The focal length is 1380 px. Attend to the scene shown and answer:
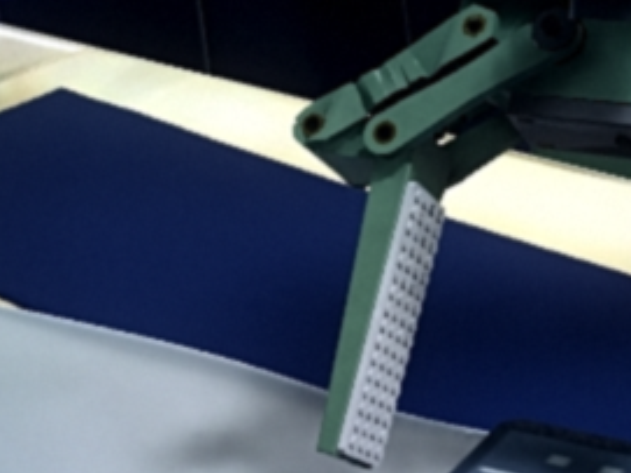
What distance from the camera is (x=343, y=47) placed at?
1.608 m

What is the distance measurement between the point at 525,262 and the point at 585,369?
12.0 centimetres

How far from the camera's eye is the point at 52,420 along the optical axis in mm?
430

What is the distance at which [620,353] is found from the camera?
71.8 cm

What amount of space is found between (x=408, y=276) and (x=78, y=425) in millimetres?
141

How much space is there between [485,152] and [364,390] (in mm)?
72

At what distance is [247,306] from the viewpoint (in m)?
0.780

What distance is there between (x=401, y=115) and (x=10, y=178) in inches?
26.25

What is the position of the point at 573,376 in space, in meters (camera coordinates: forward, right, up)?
(0.700, 0.131, -0.071)

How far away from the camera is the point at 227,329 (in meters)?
0.757

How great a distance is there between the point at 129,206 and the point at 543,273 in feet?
0.917

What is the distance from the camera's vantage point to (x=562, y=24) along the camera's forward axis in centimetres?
32.1

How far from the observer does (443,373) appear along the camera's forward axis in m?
0.708

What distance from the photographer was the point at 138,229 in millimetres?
875

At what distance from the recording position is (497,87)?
326 mm

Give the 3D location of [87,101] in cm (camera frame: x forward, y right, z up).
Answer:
(108.6, -18.0, 10.6)

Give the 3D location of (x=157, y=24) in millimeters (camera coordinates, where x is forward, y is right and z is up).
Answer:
(1463, -168, 224)
